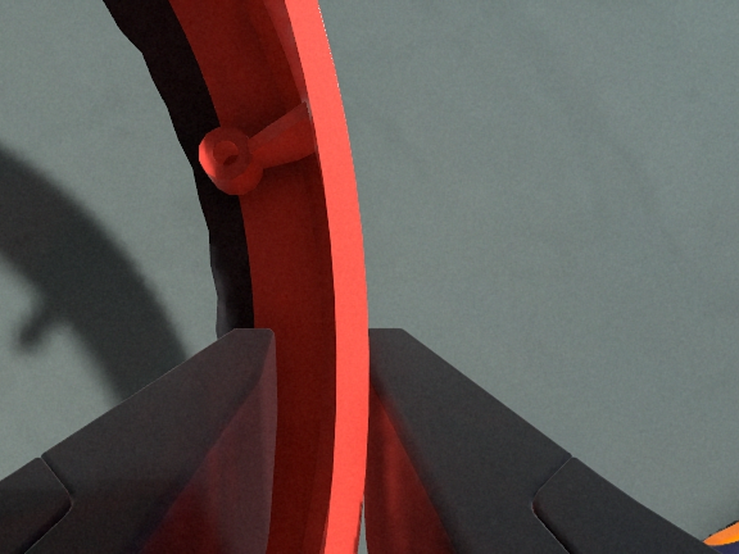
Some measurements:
Could you figure out which of the surface at column 356, row 489 and the surface at column 416, row 105 is farther away?
[1] the surface at column 356, row 489
[2] the surface at column 416, row 105
[2] the surface at column 416, row 105

I want the one farther from the camera, the surface at column 320, row 398 or the surface at column 539, row 222.
[1] the surface at column 320, row 398
[2] the surface at column 539, row 222
[2] the surface at column 539, row 222

The surface at column 466, row 193 — depth?
[1] 2.9 centimetres
[2] 22.0 centimetres
[3] 11.2 centimetres
[4] 5.7 centimetres
[2] 22.0 centimetres

